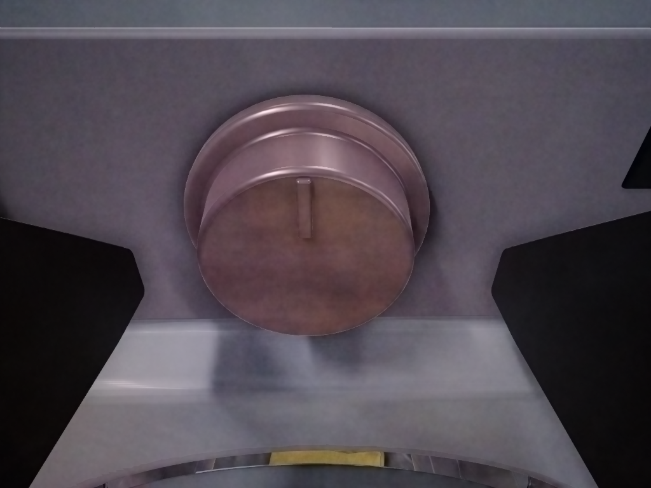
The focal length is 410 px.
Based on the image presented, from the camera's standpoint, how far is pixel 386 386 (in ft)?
0.347

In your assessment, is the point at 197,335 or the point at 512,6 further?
the point at 197,335

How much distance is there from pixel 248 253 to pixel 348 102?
0.104 ft

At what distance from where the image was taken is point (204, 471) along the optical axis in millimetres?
133

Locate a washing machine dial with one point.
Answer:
[337,183]

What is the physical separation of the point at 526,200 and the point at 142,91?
7.8 cm

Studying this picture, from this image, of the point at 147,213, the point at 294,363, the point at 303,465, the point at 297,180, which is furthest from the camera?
the point at 303,465

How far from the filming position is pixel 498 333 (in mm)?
114

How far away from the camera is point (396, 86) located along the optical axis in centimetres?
7.3

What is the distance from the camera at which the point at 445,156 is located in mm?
81

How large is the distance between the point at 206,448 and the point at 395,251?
0.089m

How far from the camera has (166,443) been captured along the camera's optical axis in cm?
11.8

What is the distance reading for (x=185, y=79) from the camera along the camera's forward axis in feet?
0.234

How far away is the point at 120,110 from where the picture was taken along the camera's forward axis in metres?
0.075

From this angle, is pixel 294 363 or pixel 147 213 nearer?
pixel 147 213

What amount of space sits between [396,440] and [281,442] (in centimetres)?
3.3

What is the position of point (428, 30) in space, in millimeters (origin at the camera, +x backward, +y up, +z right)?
(-68, 35, 17)

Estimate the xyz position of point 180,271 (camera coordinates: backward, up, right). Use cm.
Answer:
(-9.8, -0.6, -3.4)
